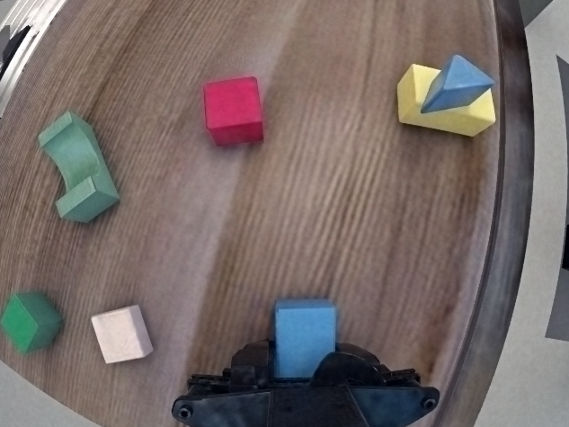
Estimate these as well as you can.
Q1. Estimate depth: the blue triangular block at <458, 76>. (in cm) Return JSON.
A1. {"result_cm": 13.1}

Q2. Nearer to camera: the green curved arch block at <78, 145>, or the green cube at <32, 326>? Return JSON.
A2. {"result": "green cube"}

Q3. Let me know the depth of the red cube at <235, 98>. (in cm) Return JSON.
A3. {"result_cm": 15.8}

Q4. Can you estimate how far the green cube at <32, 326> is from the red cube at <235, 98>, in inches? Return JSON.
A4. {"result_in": 7.2}

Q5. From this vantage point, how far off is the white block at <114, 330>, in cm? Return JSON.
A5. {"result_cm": 15.4}

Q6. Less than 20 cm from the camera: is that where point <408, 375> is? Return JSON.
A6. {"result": true}

